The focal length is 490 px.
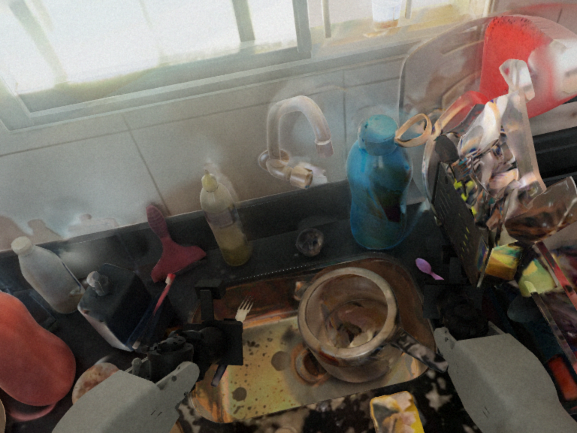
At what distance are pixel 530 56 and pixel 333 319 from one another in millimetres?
682

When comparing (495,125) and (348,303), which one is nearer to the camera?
(495,125)

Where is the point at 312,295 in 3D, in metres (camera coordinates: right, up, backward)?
(0.053, -0.170, -1.051)

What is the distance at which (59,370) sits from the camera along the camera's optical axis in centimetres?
89.4

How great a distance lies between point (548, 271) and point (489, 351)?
153 millimetres

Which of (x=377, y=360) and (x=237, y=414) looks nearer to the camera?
(x=377, y=360)

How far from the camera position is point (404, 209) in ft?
3.197

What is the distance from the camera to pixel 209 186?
89.1cm

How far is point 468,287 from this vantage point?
84.8 centimetres

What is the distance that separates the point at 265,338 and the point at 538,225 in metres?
0.677

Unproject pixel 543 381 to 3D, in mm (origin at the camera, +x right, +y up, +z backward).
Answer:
(326, -211, -608)

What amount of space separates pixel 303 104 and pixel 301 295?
0.470 m

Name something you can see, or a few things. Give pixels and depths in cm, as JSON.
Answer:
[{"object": "cutlery", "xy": [493, 134], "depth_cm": 64.3}, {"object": "coral pink water bottle", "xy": [6, 337], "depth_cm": 76.2}, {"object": "pressure cooker pot", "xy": [337, 307], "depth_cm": 113.4}, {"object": "white tap", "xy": [322, 143], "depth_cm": 69.8}, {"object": "blue water bottle", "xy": [370, 212], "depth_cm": 94.6}]

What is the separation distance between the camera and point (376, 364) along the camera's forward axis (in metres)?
0.953

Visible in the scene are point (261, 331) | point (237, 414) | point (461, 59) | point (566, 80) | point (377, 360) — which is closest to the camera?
point (566, 80)

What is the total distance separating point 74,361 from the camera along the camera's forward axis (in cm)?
95.2

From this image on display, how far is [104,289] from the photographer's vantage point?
0.872m

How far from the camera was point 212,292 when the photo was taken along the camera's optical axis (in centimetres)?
78.2
